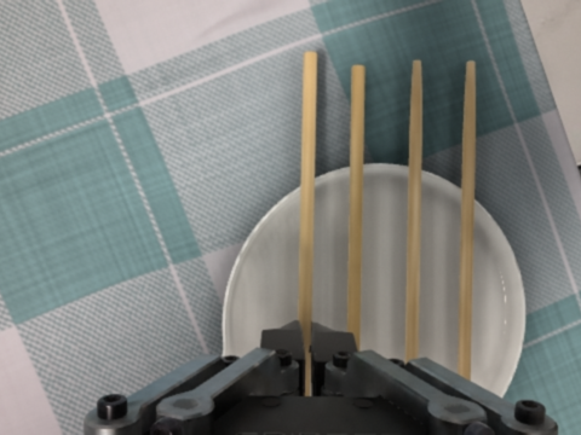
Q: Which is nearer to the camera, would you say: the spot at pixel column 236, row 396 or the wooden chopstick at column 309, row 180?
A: the spot at pixel column 236, row 396
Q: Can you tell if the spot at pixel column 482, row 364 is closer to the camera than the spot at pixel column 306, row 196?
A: no
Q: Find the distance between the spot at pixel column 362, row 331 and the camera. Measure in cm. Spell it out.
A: twenty-five centimetres
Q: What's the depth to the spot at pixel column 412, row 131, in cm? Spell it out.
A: twenty-four centimetres
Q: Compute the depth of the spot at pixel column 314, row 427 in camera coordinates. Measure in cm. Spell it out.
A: thirteen centimetres
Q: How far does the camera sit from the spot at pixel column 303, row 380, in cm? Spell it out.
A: seventeen centimetres
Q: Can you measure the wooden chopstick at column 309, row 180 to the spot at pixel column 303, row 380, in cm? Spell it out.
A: eight centimetres
